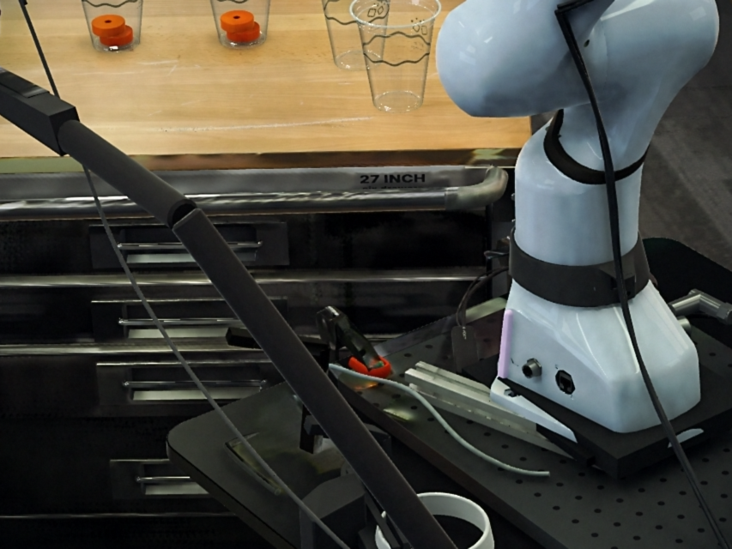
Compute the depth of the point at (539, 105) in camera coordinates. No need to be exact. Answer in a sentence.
In camera coordinates, the point at (539, 105) has a depth of 227 centimetres.

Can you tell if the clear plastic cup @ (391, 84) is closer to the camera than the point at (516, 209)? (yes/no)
no

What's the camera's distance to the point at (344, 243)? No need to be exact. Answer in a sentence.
The camera sees the point at (344, 243) at a depth of 274 centimetres.

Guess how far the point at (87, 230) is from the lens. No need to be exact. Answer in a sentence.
From the viewpoint of this photo, the point at (87, 230) is 274 centimetres away.

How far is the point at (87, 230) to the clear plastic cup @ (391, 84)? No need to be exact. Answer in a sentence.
Between the point at (87, 230) and the clear plastic cup @ (391, 84), the distance is 35 centimetres.

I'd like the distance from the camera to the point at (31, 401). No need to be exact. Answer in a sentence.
The point at (31, 401) sits 281 centimetres from the camera.

